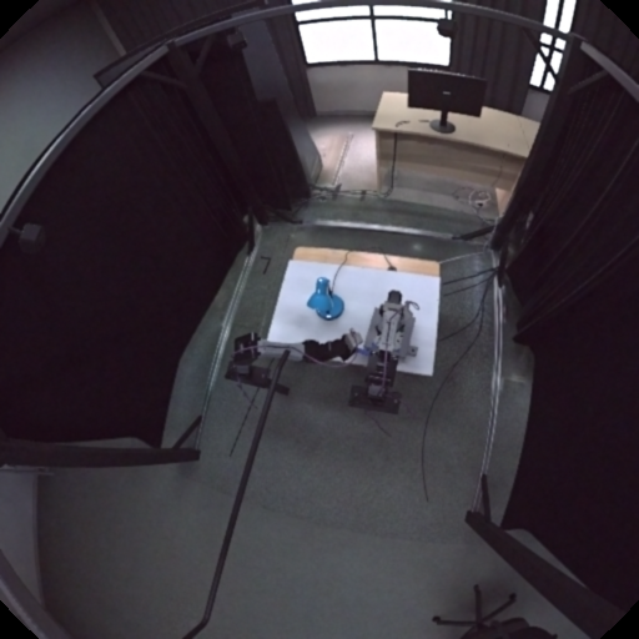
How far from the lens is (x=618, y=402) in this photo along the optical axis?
2.150 feet

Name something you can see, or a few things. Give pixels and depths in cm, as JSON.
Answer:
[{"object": "blue desk lamp", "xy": [323, 297], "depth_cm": 117.3}]

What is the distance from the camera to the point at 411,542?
4.833 ft

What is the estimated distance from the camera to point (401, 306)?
1.00m

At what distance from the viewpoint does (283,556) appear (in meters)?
1.56

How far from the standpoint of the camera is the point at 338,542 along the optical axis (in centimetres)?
155.7

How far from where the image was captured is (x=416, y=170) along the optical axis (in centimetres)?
210.1

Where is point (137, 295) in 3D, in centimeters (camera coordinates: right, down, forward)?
(-101.7, -13.6, 142.1)

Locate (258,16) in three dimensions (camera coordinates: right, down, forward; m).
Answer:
(-0.277, -1.385, 0.804)

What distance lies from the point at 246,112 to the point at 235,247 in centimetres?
105.1

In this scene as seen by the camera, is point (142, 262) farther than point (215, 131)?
No

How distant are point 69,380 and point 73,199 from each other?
2.697ft

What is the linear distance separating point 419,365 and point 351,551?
1384 mm

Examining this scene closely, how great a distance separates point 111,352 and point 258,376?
83.0cm

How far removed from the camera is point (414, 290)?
54.44 inches

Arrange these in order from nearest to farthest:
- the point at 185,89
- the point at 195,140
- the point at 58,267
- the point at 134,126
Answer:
the point at 58,267, the point at 134,126, the point at 185,89, the point at 195,140

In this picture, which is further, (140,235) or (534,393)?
(534,393)

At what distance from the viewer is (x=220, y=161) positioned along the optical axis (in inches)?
73.26
